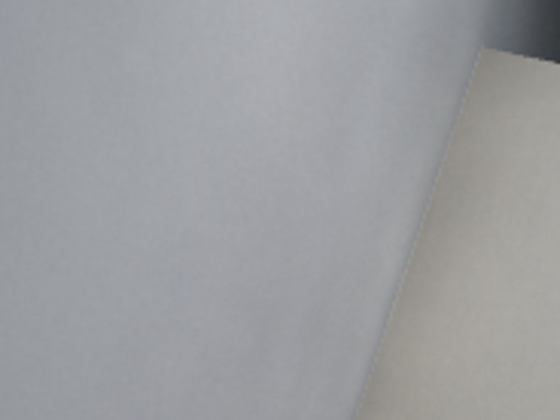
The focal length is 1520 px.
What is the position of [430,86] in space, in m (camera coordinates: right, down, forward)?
(0.155, -0.126, 1.579)

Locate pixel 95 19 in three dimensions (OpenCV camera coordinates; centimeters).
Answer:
(-10.0, -10.3, 83.9)

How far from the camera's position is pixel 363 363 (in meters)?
1.577

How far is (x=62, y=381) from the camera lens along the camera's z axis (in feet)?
2.942

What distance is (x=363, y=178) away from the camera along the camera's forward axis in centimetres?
141.8

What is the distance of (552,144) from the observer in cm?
169.0

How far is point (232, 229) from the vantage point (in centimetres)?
111.6

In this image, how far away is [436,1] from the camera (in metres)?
1.524

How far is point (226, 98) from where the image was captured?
1.048 metres

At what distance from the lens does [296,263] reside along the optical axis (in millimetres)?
1281

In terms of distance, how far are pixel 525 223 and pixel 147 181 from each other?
78.5 cm

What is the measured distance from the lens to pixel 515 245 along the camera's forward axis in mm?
1646

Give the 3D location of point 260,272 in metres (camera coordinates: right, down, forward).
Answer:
(-0.016, 0.049, 1.196)
